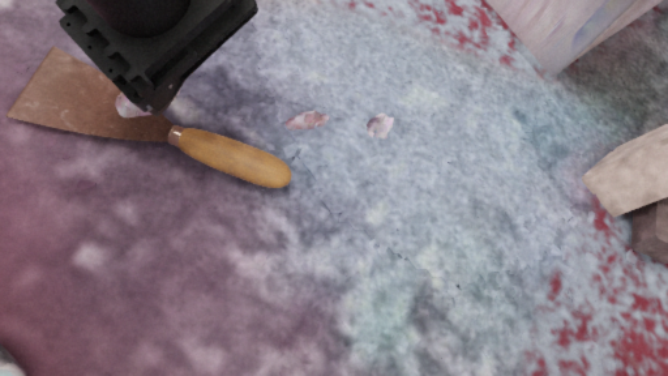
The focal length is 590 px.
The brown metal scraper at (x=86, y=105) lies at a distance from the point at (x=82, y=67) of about 37 mm.
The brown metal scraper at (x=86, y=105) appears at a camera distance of 474 mm.
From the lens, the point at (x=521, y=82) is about 619 mm away.
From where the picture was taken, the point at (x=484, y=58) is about 619 mm away.
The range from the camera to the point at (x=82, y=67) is 488 mm.
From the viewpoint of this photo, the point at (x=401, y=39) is 594 mm away.
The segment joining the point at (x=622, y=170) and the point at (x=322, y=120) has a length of 294 mm.
